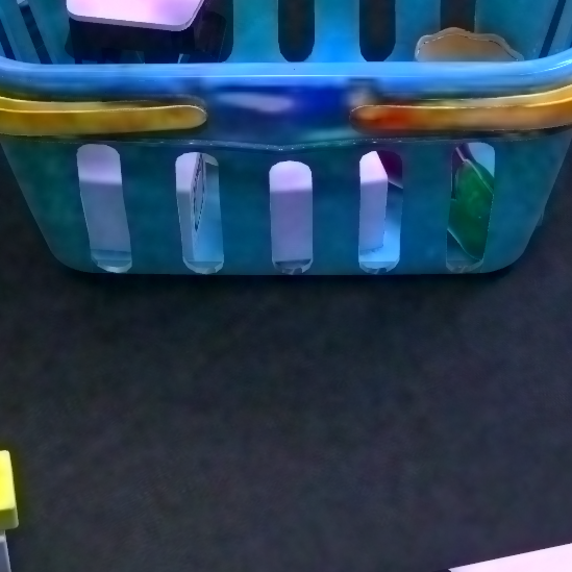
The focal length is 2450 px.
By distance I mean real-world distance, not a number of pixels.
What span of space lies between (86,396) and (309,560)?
108 mm

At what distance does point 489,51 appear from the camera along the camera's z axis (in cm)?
96.9

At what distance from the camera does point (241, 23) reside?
0.973 meters

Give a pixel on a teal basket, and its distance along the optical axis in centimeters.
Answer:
(436, 109), 79.3 centimeters

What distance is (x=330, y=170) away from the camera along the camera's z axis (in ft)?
2.771

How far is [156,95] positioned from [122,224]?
0.117 m

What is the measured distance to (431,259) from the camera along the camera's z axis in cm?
89.3

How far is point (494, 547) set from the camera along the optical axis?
0.823 m

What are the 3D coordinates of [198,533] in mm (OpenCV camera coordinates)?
(-30, 84, 830)

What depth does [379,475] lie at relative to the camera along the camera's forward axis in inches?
33.30

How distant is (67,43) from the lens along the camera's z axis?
2.823ft

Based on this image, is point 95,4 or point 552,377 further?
point 552,377

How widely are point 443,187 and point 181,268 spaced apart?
10.8 cm

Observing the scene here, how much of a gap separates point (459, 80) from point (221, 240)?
0.526ft

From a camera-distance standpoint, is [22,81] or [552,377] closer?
[22,81]

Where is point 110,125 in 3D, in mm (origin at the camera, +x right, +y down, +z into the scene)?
(-57, -52, 801)

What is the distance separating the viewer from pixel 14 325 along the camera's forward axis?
898 mm
